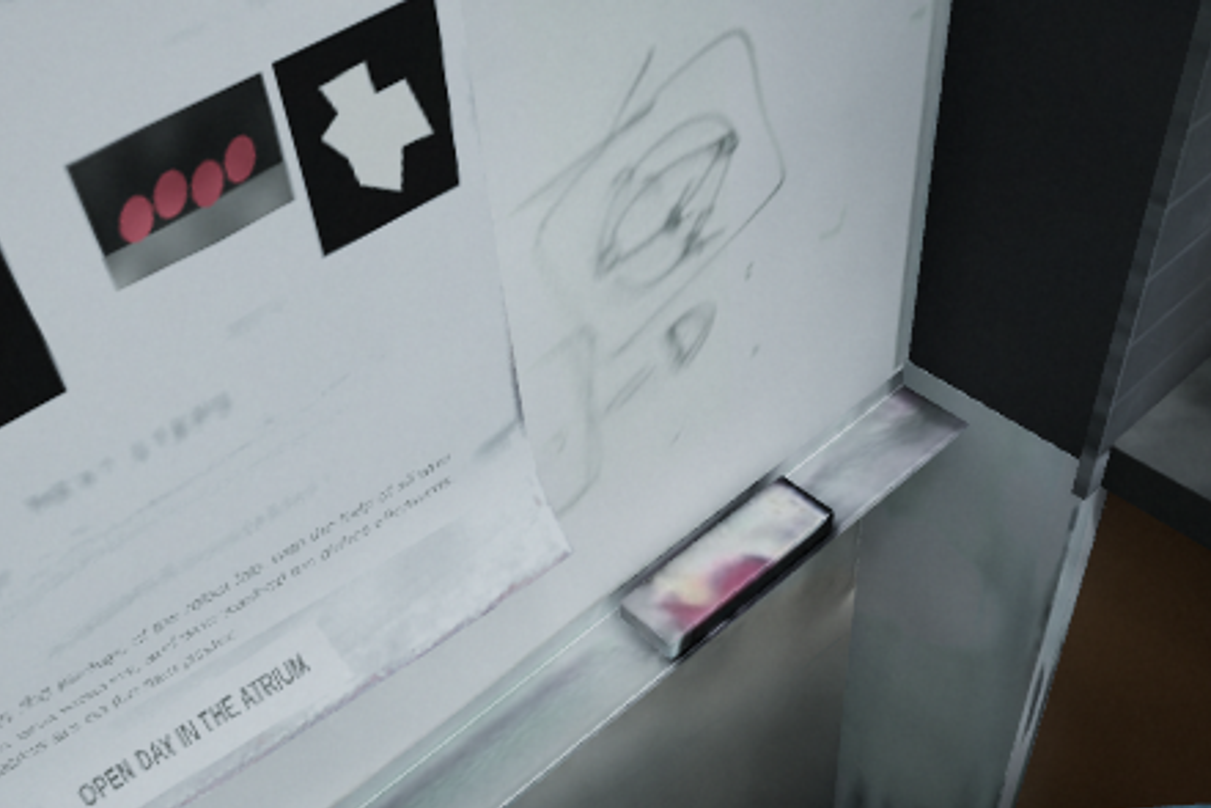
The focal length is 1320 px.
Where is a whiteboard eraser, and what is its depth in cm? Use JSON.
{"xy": [682, 600], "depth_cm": 79.4}
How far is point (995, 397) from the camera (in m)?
0.87
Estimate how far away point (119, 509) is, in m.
0.49
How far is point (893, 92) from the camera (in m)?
0.73
